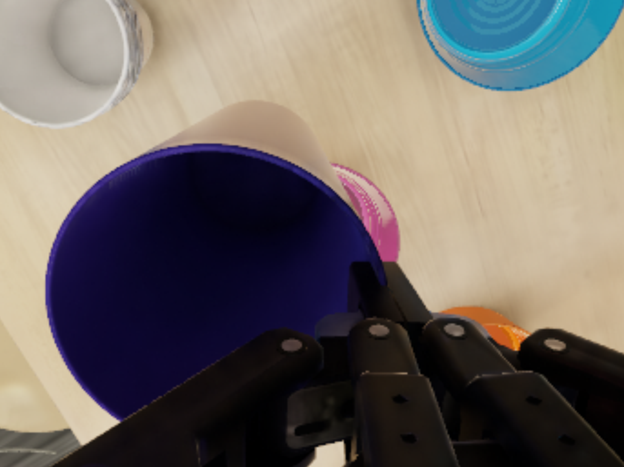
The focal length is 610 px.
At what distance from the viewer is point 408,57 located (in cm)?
41.4

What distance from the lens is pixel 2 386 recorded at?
856 millimetres

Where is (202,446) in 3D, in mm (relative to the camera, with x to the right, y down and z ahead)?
(-17, 33, 93)

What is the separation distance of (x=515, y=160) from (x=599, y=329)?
0.528 ft

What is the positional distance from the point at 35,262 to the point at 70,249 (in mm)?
332

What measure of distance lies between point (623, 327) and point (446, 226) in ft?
0.56

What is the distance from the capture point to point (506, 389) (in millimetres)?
99

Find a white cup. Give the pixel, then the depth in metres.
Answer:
[80, 17], 0.361 metres

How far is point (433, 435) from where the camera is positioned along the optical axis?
0.287 feet

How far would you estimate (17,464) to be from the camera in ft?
5.52

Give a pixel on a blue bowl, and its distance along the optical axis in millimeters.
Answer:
(519, 0), 401 millimeters

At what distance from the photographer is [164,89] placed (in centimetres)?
41.3

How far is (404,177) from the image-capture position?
0.44m

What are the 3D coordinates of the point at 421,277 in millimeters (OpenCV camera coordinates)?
(82, 34, 473)

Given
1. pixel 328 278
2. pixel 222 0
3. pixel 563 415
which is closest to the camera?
pixel 563 415

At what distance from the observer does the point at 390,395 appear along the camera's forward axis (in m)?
0.10

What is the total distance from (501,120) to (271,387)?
0.37 meters

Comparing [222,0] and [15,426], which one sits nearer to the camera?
[222,0]

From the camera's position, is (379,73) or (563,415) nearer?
(563,415)
